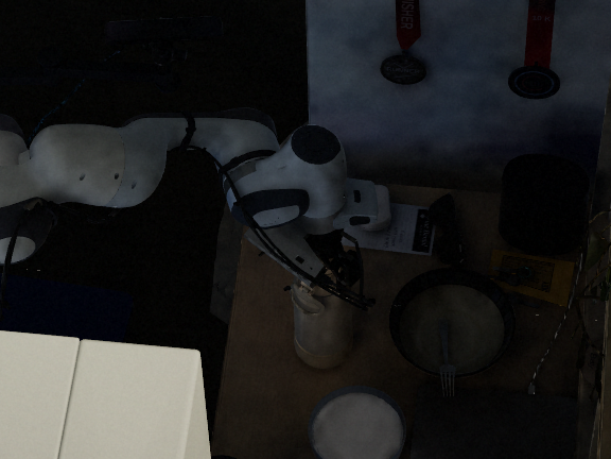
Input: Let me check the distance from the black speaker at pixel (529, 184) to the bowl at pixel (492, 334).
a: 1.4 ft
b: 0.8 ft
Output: b
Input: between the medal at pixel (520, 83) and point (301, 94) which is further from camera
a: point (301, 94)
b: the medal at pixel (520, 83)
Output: a
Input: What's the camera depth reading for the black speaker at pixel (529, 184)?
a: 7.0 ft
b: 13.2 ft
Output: b
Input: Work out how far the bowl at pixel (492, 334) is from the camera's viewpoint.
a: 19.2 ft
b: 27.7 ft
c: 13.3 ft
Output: c
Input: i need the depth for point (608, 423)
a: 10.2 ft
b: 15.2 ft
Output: a
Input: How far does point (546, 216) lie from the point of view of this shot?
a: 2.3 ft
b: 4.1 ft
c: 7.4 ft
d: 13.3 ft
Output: d
